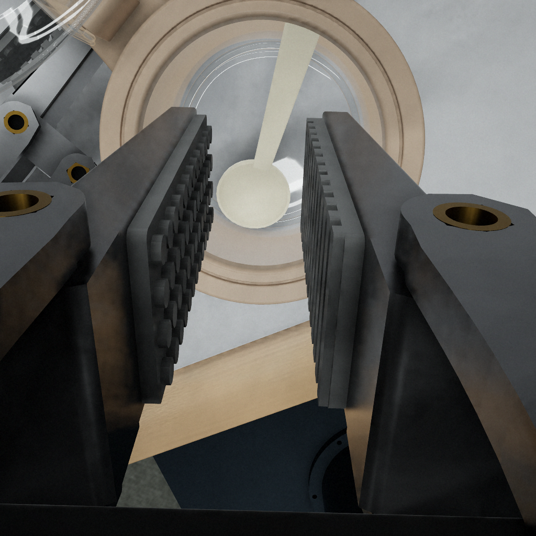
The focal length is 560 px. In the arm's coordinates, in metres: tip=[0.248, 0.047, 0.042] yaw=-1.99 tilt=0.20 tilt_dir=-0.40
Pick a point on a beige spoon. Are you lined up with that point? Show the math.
Beige spoon: pixel (241, 191)
Spot straight below the gripper: (265, 146)
Error right in the picture ≈ -0.010 m
Error up in the picture ≈ -0.019 m
Picture right, in the arm's axes = (cos(yaw), sin(yaw)) = (cos(-1.99), sin(-1.99)) = (-0.407, -0.913)
Picture up, in the arm's axes = (-sin(yaw), cos(yaw)) = (0.913, -0.407)
Move = error right * picture right + error up * picture up = -0.010 * (-0.407, -0.913) + (-0.019) * (0.913, -0.407) = (-0.013, 0.017) m
Target = tip + move = (0.248, 0.047) + (-0.013, 0.017) = (0.235, 0.064) m
Distance to move = sqrt((-0.013)^2 + 0.017^2) = 0.021 m
Lined up (within 0.02 m)? 0.021 >= 0.02, so no
